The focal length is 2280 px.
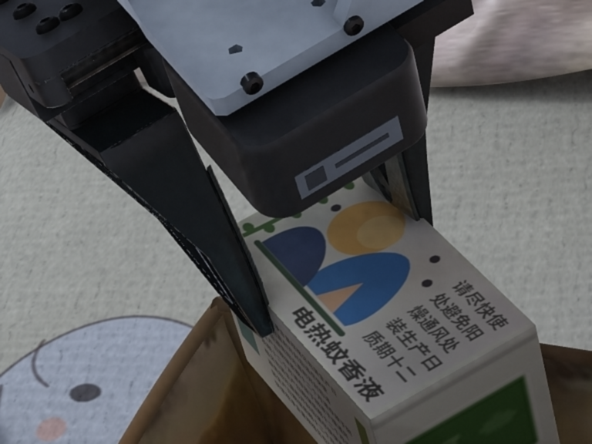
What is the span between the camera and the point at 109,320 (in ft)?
3.225

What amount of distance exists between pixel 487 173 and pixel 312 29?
0.565m

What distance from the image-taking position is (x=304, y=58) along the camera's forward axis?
456 millimetres

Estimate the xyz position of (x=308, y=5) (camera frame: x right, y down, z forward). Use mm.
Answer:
(3, -44, 463)

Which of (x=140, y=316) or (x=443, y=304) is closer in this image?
(x=443, y=304)

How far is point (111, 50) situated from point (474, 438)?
5.06 inches

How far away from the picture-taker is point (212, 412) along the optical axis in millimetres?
628

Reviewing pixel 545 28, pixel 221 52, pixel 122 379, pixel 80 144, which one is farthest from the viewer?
pixel 545 28

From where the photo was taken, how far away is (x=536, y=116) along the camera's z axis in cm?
104.3

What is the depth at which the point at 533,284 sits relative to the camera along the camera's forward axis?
952mm

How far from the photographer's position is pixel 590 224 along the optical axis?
0.976 metres

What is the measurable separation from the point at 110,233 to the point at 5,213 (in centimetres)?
6.0

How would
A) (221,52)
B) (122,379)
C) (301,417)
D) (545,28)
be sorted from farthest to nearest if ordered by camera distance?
(545,28)
(122,379)
(301,417)
(221,52)

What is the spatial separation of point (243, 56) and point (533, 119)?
0.598 m

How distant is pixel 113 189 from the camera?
1057mm

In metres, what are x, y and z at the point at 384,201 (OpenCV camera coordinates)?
(0.022, -0.005, 0.580)

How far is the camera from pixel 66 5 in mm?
512

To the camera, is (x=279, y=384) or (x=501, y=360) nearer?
(x=501, y=360)

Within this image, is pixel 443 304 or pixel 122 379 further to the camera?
pixel 122 379

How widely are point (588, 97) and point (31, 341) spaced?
0.280m

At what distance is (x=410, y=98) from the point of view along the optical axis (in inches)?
18.23

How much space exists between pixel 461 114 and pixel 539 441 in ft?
1.670

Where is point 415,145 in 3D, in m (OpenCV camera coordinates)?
(0.029, -0.019, 0.556)
